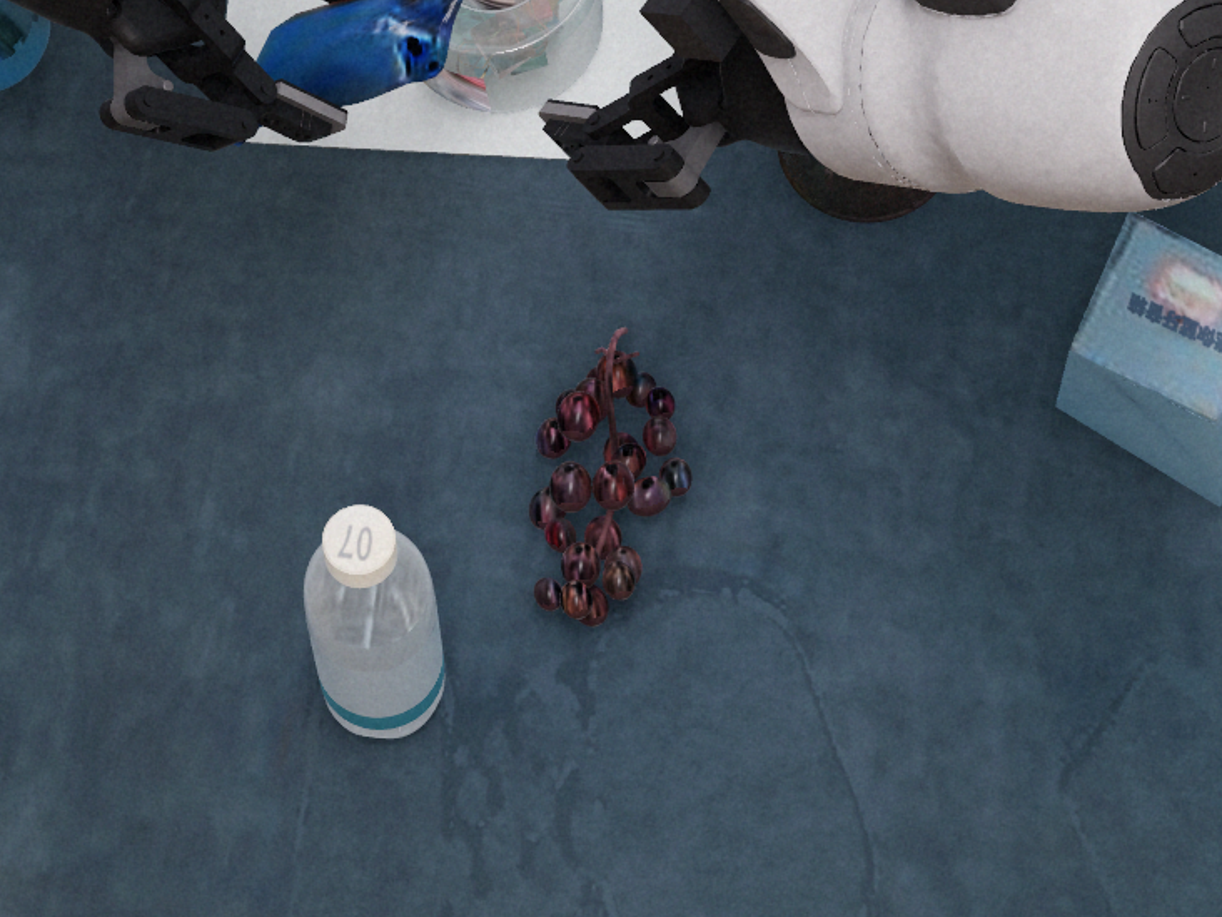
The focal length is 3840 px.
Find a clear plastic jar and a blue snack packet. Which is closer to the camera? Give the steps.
Clear plastic jar: pixel (510, 86), depth ≈ 178.3 cm
Blue snack packet: pixel (363, 60), depth ≈ 153.2 cm
Comparison: 153.2 < 178.3
Answer: blue snack packet
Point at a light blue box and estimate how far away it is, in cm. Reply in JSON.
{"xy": [1209, 363], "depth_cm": 167.4}
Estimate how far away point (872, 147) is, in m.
1.35
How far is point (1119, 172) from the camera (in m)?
1.26
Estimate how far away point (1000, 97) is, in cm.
127.5
